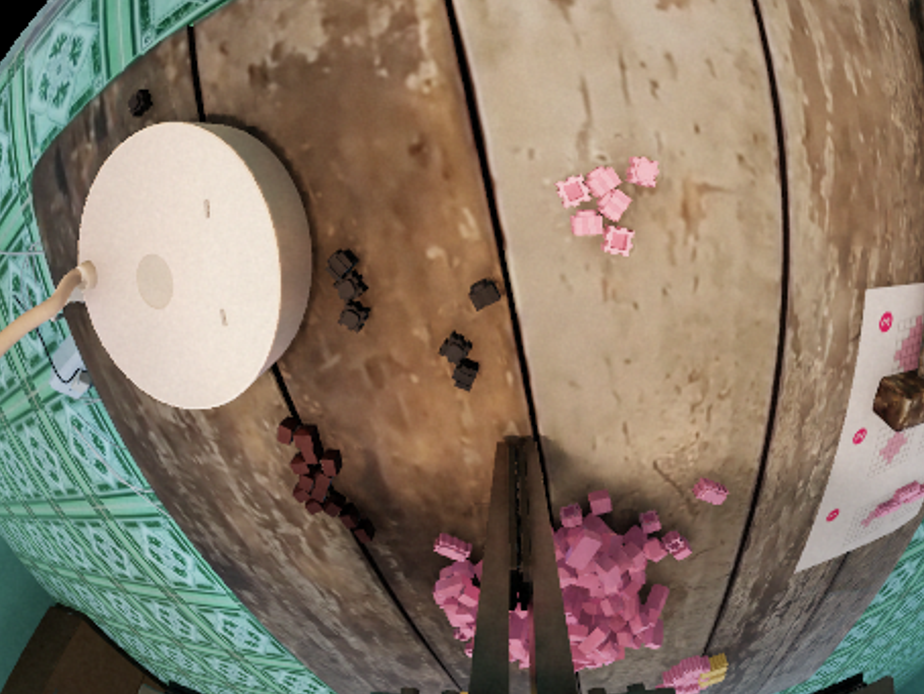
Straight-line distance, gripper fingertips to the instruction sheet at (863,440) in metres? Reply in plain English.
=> About 0.173m from the instruction sheet at (863,440).
